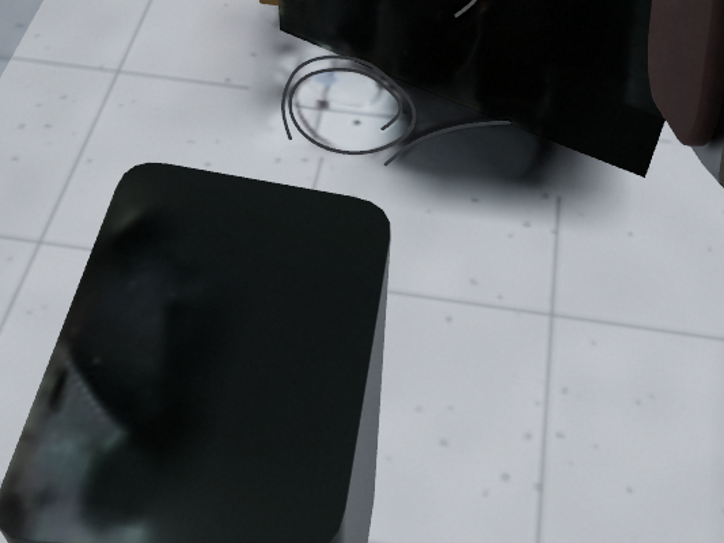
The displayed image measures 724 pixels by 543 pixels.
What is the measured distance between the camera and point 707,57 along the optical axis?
4.52 inches

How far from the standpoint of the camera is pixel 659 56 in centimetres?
13.7

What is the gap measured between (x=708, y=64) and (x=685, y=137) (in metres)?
0.011

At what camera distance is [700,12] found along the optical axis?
0.384 feet

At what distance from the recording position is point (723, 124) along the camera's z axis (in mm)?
117

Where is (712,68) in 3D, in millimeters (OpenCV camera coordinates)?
(40, -23, 115)

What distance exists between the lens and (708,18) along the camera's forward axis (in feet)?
0.373

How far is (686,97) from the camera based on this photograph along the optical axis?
0.404 feet

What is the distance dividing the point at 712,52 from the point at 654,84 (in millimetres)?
26

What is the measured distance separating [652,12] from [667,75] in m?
0.013

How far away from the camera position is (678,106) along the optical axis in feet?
0.417

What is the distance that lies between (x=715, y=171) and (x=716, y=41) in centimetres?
1.6

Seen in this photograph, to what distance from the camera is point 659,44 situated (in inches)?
5.40

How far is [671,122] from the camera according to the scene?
130 mm

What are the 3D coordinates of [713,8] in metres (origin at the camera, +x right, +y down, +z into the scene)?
(0.039, -0.029, 0.112)

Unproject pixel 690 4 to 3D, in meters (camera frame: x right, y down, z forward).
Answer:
(0.039, -0.032, 0.121)
